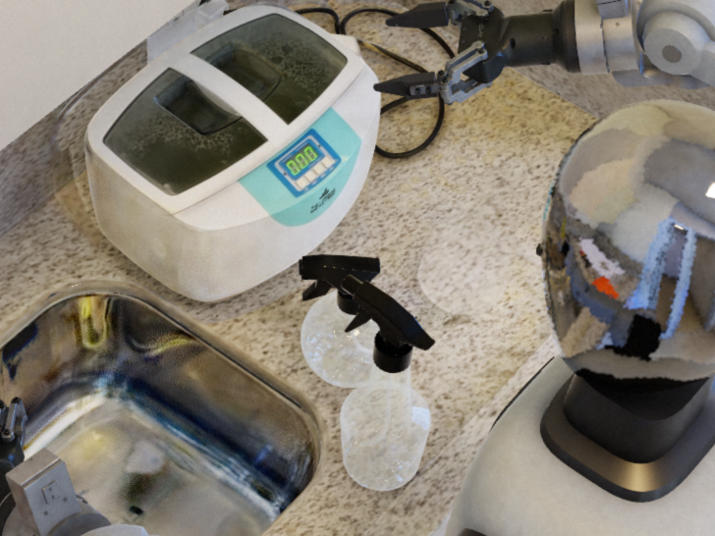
How much distance lies between the white ultrasonic cleaner located at (259, 207) and point (401, 308), point to point?
(a) 0.24 meters (b) 0.51 meters
(a)
Given point (592, 482) and the white ultrasonic cleaner located at (259, 207), return the one farther from the camera.
(a) the white ultrasonic cleaner located at (259, 207) (b) point (592, 482)
(a)
Quick one: depth of the clear spray bottle located at (393, 408)?
(a) 1.87 meters (b) 0.39 meters (c) 1.11 meters (d) 0.65 meters
(a)
how about point (605, 507), is it farther than 3 meters from the camera
(a) Yes (b) No
(b)
Depth reading at point (80, 475)?
(a) 1.34 meters (b) 0.83 meters (c) 2.17 meters
(c)
how far is it point (412, 246) to point (592, 482)
(a) 0.40 meters (b) 0.74 meters (c) 2.47 meters (d) 1.35 meters
(b)
When you look at this picture and think about how far things are from the camera, which would you say is nearer, point (412, 246) or point (401, 308)?
(a) point (401, 308) (b) point (412, 246)
(a)
what is distance between the clear spray bottle located at (393, 408) and point (285, 434)
(a) 0.12 meters (b) 0.24 meters (c) 0.08 meters (d) 0.17 meters
(b)
